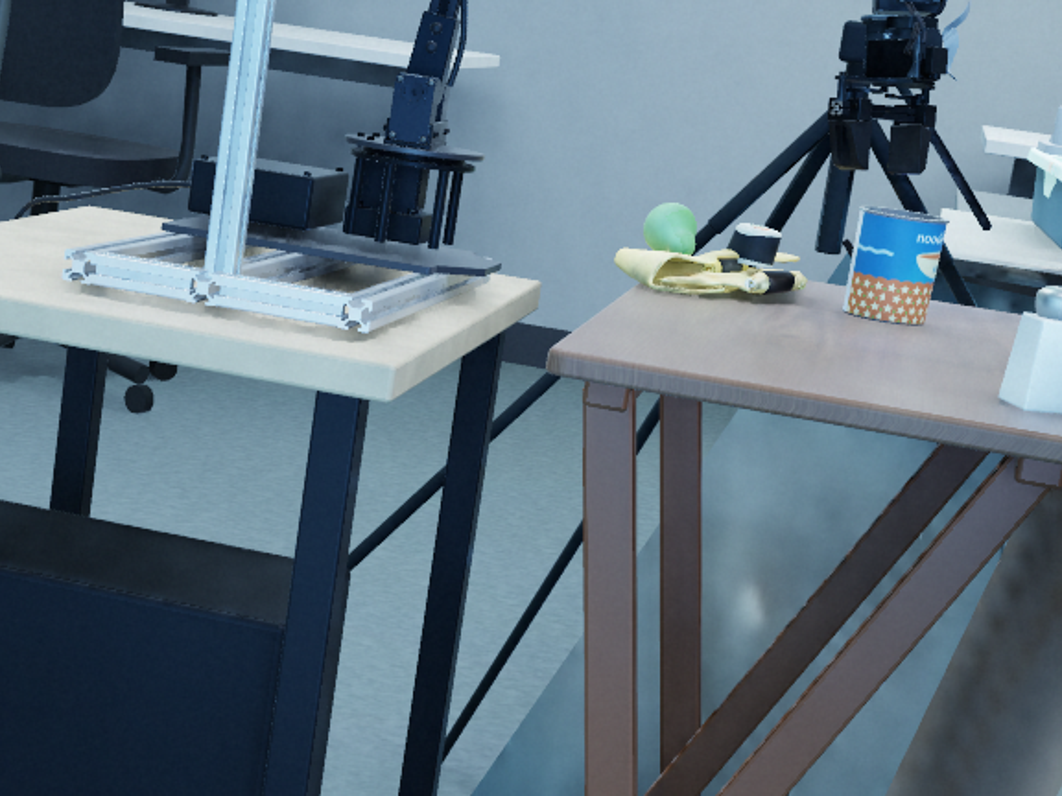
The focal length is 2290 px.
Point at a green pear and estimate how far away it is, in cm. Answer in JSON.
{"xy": [677, 220], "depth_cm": 175.6}
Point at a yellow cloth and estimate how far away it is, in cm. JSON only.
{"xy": [651, 273], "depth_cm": 168.7}
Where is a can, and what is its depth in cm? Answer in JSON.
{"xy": [873, 284], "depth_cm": 168.7}
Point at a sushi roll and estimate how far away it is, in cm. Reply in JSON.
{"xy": [753, 238], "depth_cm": 177.2}
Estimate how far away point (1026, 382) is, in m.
1.364
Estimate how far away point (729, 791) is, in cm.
144.2
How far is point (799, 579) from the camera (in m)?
2.034
